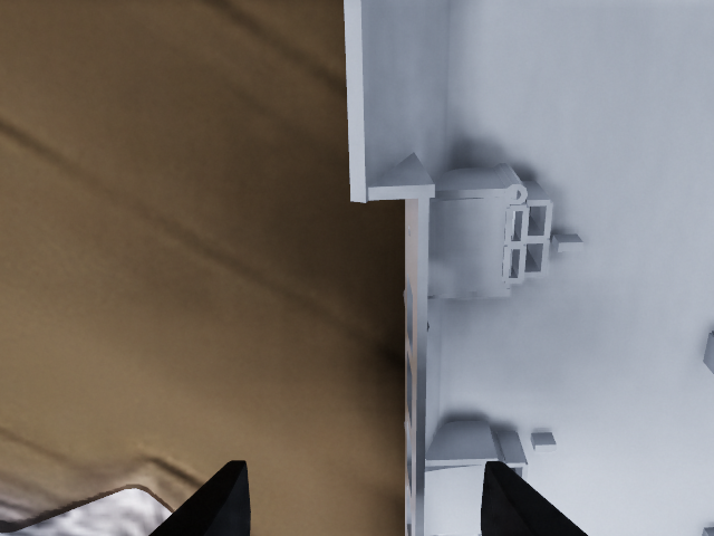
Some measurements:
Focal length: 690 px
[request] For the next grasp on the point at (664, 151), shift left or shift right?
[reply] Right
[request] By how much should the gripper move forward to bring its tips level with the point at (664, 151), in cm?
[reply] 4.0 cm
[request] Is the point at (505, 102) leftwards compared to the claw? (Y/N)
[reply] N
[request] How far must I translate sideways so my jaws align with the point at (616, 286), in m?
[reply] Right by 0.055 m
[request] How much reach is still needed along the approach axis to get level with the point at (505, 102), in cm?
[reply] 3.9 cm
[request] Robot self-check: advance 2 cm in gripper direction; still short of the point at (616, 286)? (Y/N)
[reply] Y
